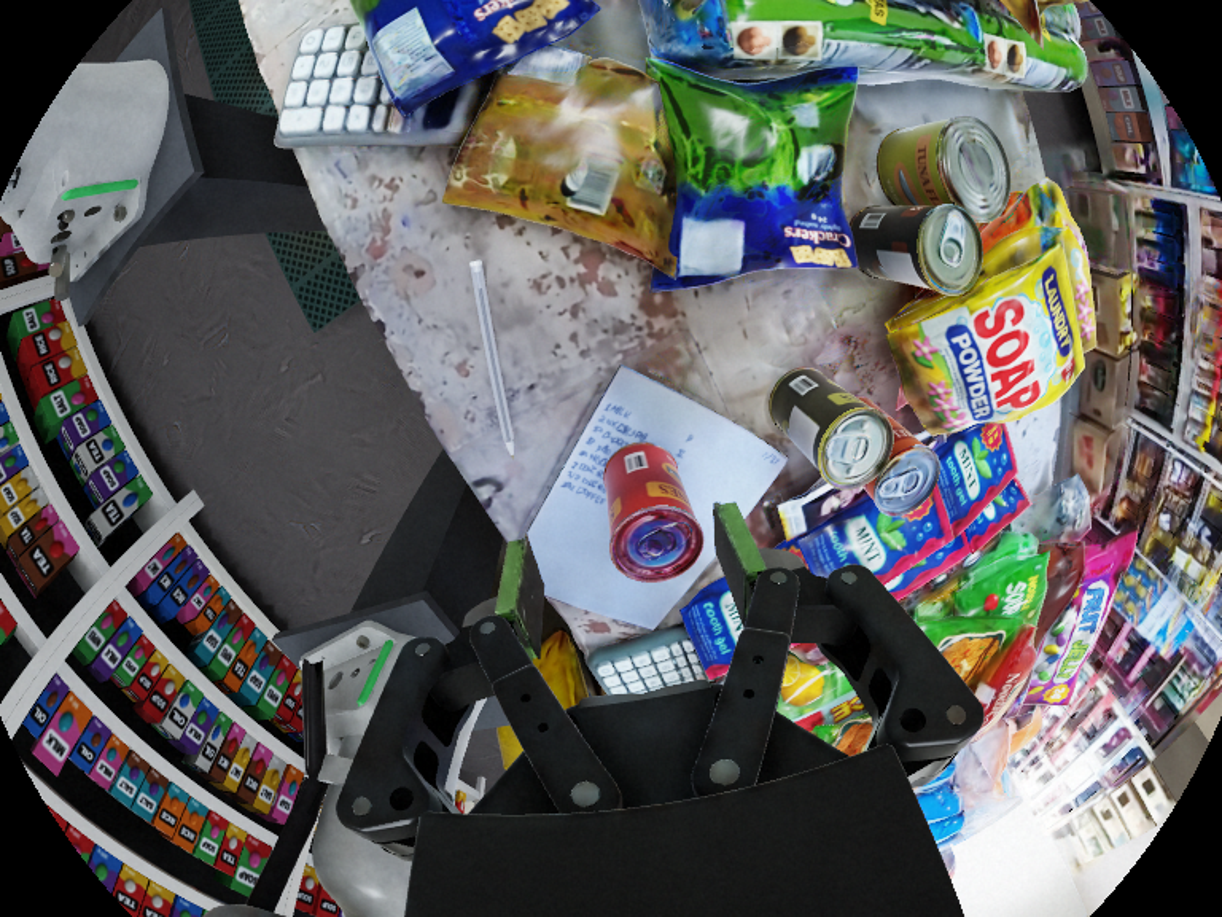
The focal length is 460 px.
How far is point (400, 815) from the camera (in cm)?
6.6
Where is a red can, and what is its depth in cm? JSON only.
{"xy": [670, 535], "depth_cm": 25.3}
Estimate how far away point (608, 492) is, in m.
0.295
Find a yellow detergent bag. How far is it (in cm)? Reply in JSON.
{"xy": [1020, 323], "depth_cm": 19.8}
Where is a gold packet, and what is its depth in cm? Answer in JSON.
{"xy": [575, 155], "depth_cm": 20.2}
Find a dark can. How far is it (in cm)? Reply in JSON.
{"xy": [836, 430], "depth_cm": 24.0}
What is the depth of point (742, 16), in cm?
13.6
